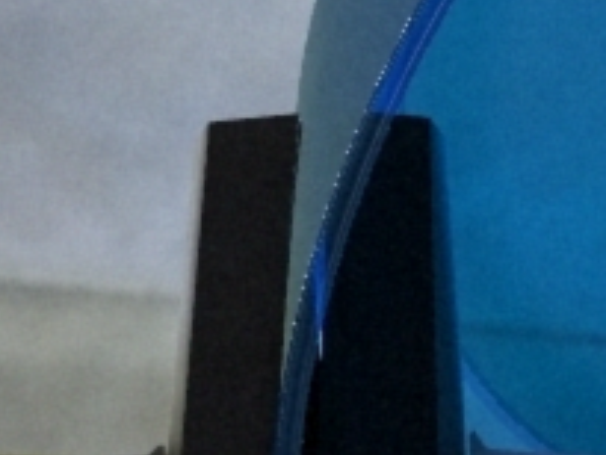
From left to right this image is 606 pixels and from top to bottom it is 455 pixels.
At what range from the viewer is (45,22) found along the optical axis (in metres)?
0.211

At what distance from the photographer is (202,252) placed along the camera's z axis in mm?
126

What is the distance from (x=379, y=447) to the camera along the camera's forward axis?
0.114m

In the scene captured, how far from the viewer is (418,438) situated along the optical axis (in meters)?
0.114

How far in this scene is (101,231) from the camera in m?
0.223

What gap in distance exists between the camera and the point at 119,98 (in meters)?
0.216

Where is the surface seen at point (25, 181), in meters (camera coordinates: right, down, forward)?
(-0.027, -0.004, 0.218)

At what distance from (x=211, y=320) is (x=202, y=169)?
1.3cm

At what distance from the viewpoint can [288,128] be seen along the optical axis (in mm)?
135

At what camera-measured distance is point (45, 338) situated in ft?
0.745

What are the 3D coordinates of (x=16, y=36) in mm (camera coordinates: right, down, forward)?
(-27, -18, 211)

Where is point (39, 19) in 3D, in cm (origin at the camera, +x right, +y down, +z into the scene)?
(-2.5, -1.9, 21.1)

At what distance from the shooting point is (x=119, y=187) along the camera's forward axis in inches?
8.70
